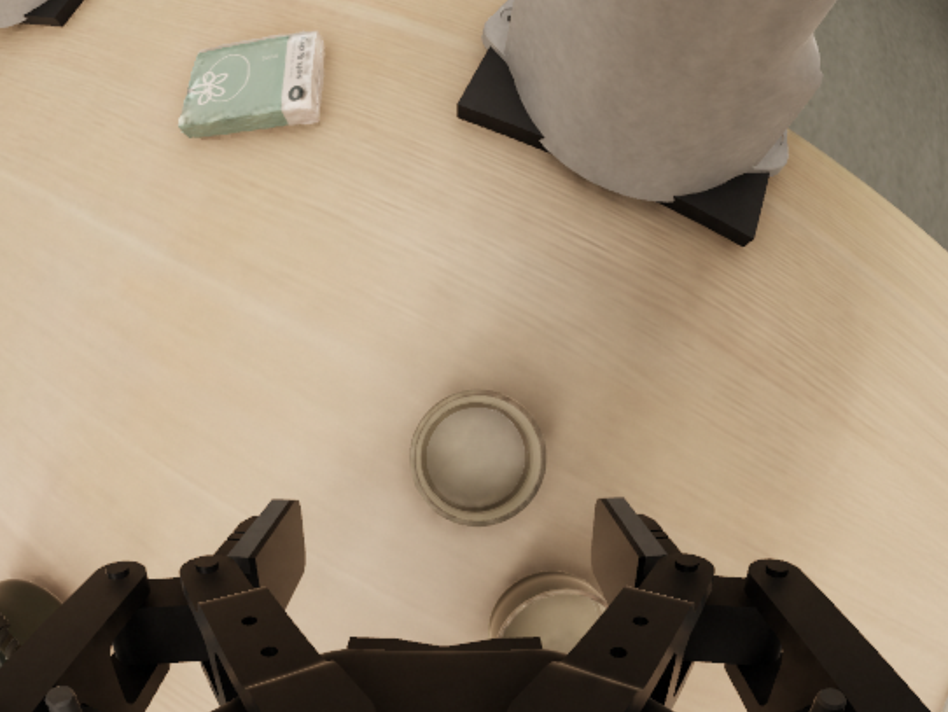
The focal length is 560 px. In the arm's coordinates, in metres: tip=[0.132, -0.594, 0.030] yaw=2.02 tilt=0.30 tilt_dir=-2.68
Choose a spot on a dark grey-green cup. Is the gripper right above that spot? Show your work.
Dark grey-green cup: at (471, 459)
Where the gripper would land: (450, 496)
Offset right in the image ≈ 0.010 m
Offset up in the image ≈ 0.018 m
Image right, in the arm's axes = (cos(yaw), sin(yaw)) = (cos(2.02), sin(2.02)) = (-0.434, 0.901)
Image up, in the arm's axes = (-sin(yaw), cos(yaw)) = (-0.901, -0.434)
Move = offset right × image right + offset up × image up = 0.010 × (-0.434, 0.901) + 0.018 × (-0.901, -0.434) = (-0.021, 0.001) m
New position = tip + move = (0.132, -0.594) + (-0.021, 0.001) = (0.111, -0.593) m
Length of the move = √((-0.021)² + 0.001²) = 0.021 m
Lined up (within 0.02 m)? 0.021 ≥ 0.02, so no
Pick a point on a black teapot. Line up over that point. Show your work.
Black teapot: at (13, 616)
Where the gripper would land: (450, 496)
Offset right in the image ≈ -0.220 m
Offset up in the image ≈ -0.068 m
Image right, in the arm's axes = (cos(yaw), sin(yaw)) = (cos(2.02), sin(2.02)) = (-0.434, 0.901)
Image up, in the arm's axes = (-sin(yaw), cos(yaw)) = (-0.901, -0.434)
Move = offset right × image right + offset up × image up = -0.220 × (-0.434, 0.901) + (-0.068) × (-0.901, -0.434) = (0.157, -0.169) m
New position = tip + move = (0.132, -0.594) + (0.157, -0.169) = (0.289, -0.763) m
Length of the move = √(0.157² + (-0.169)²) = 0.231 m
Lined up before moving (within 0.02 m)? 0.231 ≥ 0.02, so no
